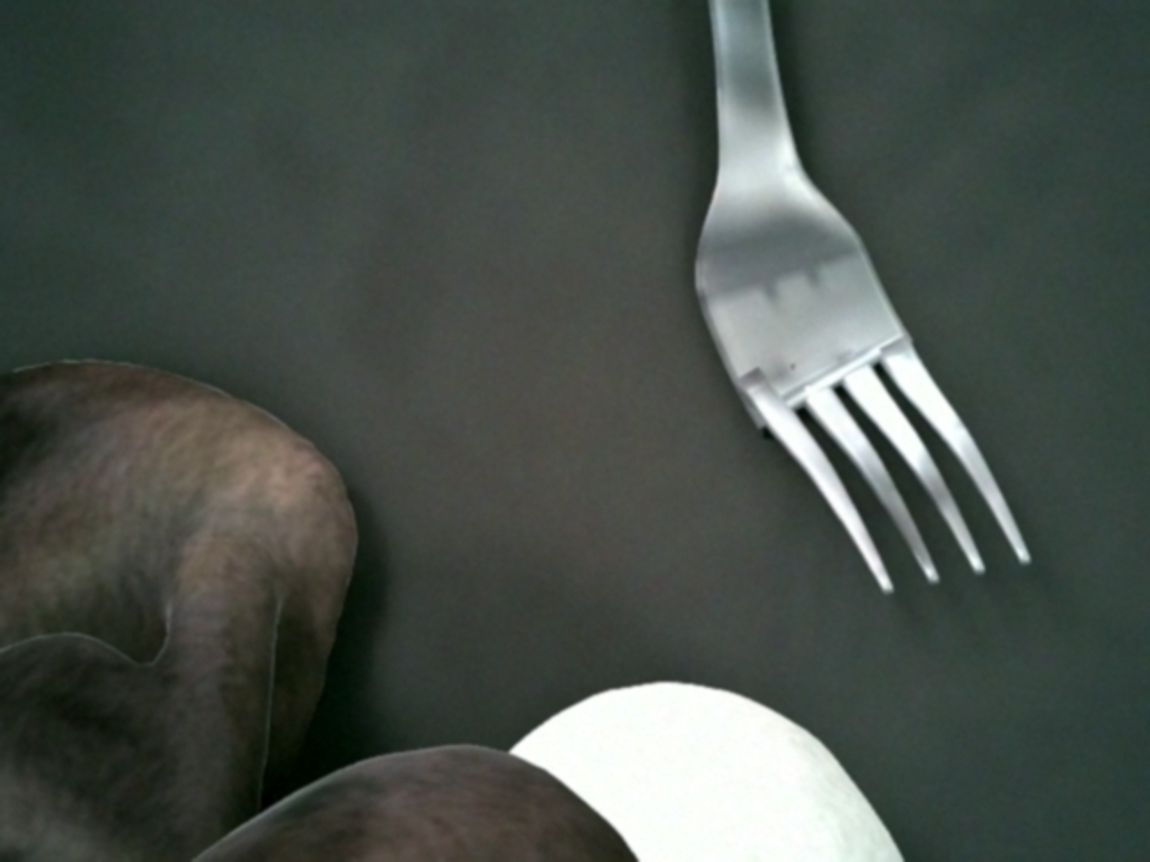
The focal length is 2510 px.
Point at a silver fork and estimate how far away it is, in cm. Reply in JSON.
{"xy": [813, 275], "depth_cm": 32.5}
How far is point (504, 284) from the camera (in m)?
0.332
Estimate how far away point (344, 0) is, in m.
0.339
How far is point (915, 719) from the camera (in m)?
0.320
